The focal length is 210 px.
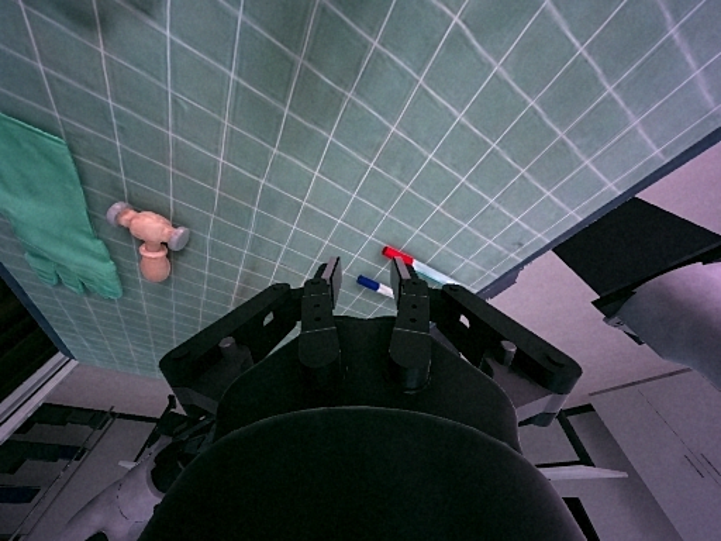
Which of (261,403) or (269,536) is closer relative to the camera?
(269,536)

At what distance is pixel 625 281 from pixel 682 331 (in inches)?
3.30

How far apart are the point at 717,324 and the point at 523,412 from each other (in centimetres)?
44.4

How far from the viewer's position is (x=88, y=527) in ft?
1.067

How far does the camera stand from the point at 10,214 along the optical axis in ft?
0.879

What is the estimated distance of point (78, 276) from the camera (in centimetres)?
34.5

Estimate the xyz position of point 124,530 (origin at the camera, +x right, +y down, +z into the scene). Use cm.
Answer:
(-36.4, 40.1, 32.9)

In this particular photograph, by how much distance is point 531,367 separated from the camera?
6.9cm

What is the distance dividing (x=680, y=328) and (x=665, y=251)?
112mm

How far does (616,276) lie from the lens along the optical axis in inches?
13.77

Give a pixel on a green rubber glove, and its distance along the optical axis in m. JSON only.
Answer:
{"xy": [54, 227], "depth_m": 0.278}

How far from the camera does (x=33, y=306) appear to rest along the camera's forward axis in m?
0.424

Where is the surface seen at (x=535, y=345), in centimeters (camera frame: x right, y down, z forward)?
(6.0, 2.6, 7.3)

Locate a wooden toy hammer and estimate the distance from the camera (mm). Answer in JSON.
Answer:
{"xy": [118, 214], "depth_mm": 249}

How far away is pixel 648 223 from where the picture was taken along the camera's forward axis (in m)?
0.345

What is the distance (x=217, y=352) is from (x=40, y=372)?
1065mm

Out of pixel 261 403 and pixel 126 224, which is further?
pixel 126 224

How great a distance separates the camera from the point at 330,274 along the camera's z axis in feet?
0.420

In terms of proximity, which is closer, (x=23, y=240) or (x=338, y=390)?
(x=338, y=390)
